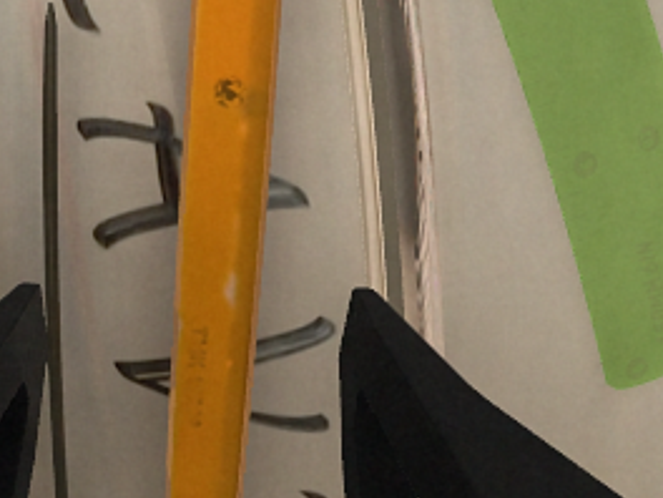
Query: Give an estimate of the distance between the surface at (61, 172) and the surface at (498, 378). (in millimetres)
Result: Around 104 millimetres
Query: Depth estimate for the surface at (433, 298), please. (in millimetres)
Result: Around 174 millimetres
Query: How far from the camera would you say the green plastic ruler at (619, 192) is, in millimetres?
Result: Around 169 millimetres
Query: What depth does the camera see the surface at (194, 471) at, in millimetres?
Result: Around 165 millimetres
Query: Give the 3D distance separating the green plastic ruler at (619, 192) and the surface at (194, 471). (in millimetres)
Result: Around 108 millimetres
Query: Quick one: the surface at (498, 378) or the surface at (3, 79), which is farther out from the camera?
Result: The surface at (498, 378)
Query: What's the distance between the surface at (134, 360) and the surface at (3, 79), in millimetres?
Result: Around 64 millimetres
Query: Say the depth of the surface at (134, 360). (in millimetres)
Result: Around 166 millimetres
